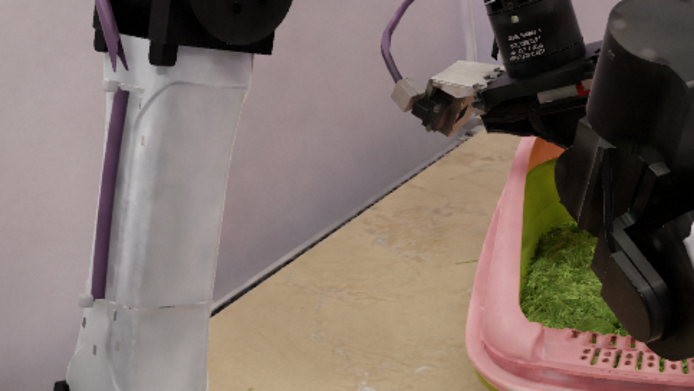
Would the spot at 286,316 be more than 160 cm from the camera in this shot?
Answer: no
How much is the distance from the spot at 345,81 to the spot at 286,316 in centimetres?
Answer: 30.9 cm
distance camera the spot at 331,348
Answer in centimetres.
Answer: 76.1 cm
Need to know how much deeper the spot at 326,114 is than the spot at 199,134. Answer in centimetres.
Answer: 56.0 cm
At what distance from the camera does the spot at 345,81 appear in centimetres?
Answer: 100.5 cm
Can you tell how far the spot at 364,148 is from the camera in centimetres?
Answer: 105.2 cm
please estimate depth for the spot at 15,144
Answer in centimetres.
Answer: 72.5 cm
